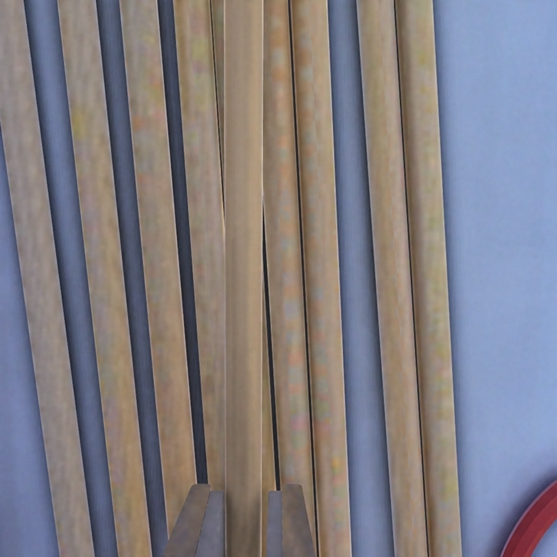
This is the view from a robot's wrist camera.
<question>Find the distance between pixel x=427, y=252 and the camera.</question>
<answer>142 mm or so.</answer>
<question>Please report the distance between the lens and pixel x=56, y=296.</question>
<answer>I'd say 146 mm.</answer>
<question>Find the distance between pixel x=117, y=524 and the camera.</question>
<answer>Depth: 153 mm.</answer>
